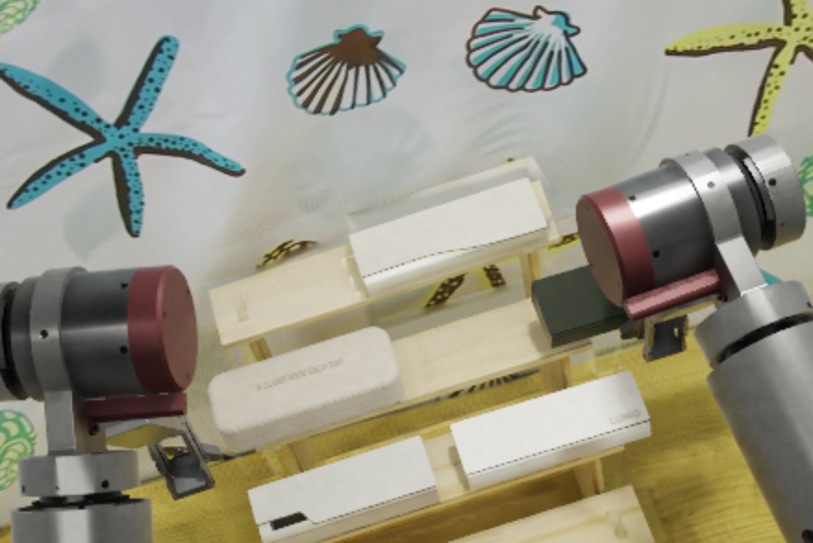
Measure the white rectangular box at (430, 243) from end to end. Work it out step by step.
Physical span ≈ 15.9 cm
Endpoints: (359, 266), (540, 208)
Apparent span = √((540 - 359)² + (266 - 208)²) = 190 px
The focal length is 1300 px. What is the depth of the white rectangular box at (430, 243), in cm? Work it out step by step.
Depth = focal length × physical span / apparent span = 1300 × 15.9 / 190 = 108.8 cm
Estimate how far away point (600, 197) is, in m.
0.70
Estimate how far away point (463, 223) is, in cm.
109.7
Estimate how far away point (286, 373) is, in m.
1.11
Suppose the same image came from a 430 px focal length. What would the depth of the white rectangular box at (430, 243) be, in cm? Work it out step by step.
Depth = focal length × physical span / apparent span = 430 × 15.9 / 190 = 36.0 cm
